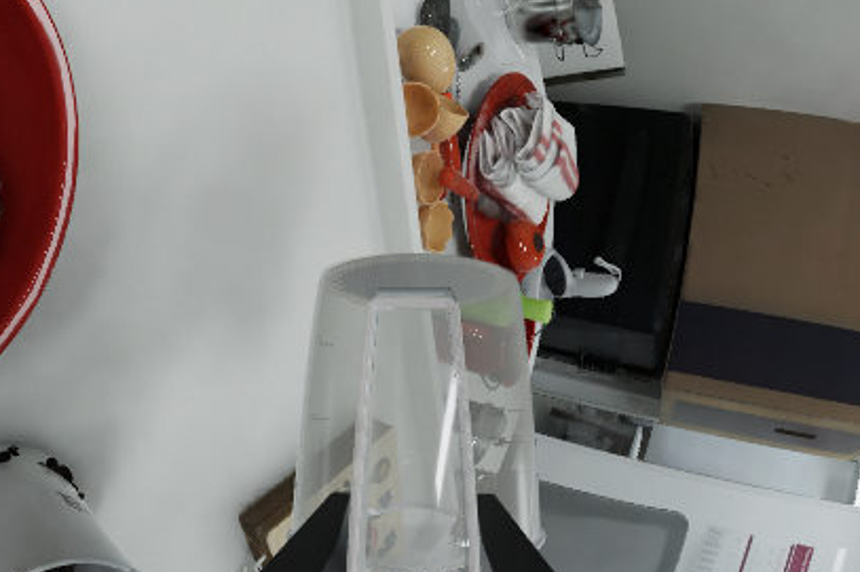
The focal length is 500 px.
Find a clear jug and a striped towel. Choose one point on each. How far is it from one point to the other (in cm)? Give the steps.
Clear jug: pixel (430, 393), depth: about 9.1 cm
Striped towel: pixel (548, 146), depth: about 49.3 cm
Gap across the image: about 19.7 cm
Depth gap = 49.3 - 9.1 = 40.2 cm
Straight-line distance = sqrt(gap across the image^2 + depth gap^2) = sqrt(19.7^2 + 40.2^2) = 44.8 cm
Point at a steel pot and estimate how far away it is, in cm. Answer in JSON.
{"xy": [537, 17], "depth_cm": 51.2}
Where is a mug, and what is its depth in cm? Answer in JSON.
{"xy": [11, 532], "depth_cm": 11.5}
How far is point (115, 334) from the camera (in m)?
0.218
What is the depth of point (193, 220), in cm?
25.0
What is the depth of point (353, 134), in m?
0.350
